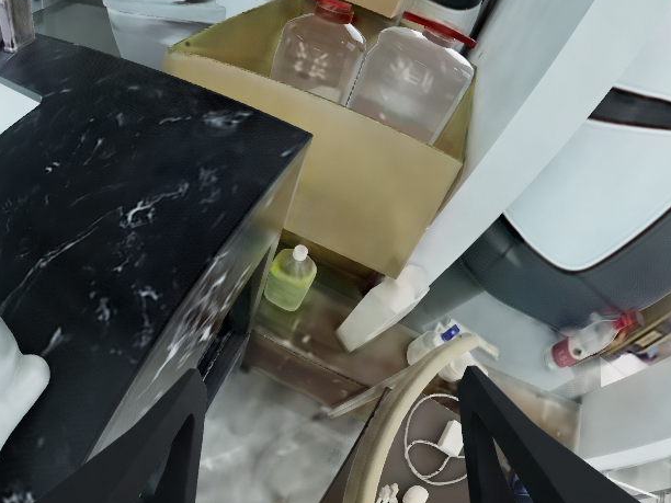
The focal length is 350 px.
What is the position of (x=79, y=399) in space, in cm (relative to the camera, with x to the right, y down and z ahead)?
(-15.1, 8.7, 15.4)

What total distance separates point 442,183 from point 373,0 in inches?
20.55

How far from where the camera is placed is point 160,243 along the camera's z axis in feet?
0.748

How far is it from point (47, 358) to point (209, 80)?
0.535 m

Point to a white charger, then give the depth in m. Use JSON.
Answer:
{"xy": [448, 438], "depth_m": 0.618}

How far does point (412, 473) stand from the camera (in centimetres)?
58.2

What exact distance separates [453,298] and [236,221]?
0.878 m

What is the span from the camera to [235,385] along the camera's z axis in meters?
0.983

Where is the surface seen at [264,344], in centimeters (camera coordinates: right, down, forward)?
(-17.2, 22.7, 82.0)

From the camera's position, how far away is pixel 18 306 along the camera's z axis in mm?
165

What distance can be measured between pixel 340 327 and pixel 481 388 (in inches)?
29.14

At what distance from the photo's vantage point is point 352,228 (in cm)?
63.6

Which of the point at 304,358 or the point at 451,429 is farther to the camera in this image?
the point at 304,358

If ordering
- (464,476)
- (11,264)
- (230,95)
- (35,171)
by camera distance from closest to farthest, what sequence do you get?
1. (11,264)
2. (35,171)
3. (230,95)
4. (464,476)

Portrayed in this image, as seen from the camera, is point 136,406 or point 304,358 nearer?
point 136,406

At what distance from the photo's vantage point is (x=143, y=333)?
191 mm

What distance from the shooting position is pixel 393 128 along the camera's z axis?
537 mm

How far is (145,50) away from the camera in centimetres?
87.5
